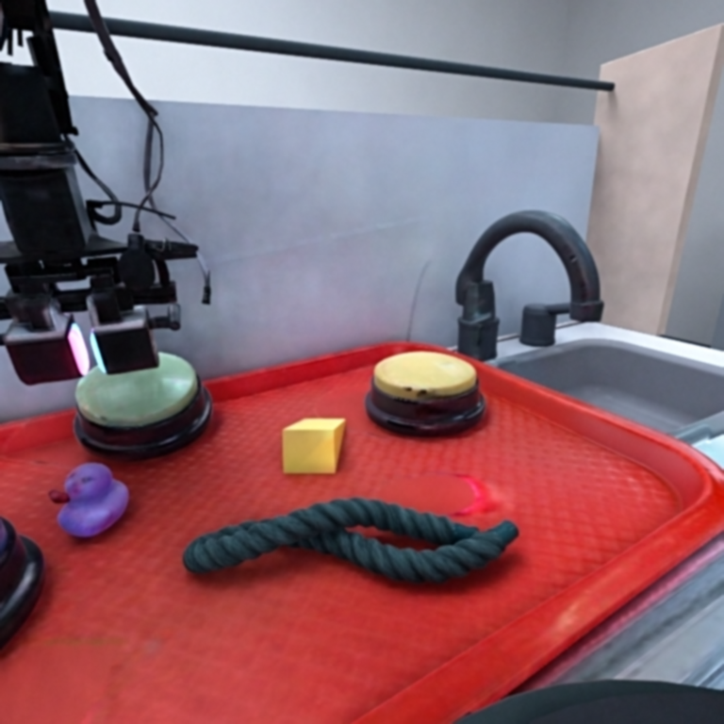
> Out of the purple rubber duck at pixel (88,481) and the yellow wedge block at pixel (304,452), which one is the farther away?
the yellow wedge block
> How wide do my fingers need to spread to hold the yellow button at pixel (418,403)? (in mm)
approximately 84 mm
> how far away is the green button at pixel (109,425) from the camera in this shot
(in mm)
approximately 259 mm
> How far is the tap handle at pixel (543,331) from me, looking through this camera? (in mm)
approximately 455 mm
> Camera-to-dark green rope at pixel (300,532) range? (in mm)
approximately 178 mm
